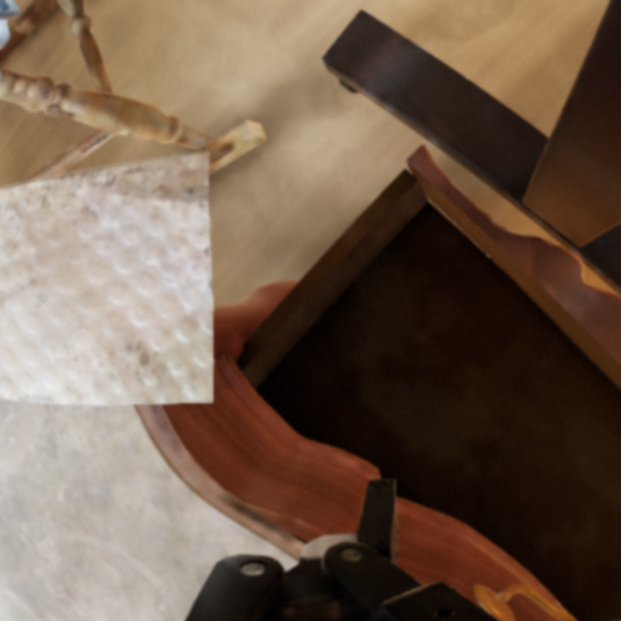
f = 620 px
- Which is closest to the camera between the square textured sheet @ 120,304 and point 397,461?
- The square textured sheet @ 120,304.
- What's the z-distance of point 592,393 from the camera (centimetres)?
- About 39.4 centimetres.
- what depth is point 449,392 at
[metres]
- About 0.419 metres.
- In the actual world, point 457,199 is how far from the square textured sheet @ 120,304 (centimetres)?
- About 19.6 centimetres.
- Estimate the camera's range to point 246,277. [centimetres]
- About 78.0 centimetres.
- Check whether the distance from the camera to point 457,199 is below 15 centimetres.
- No.
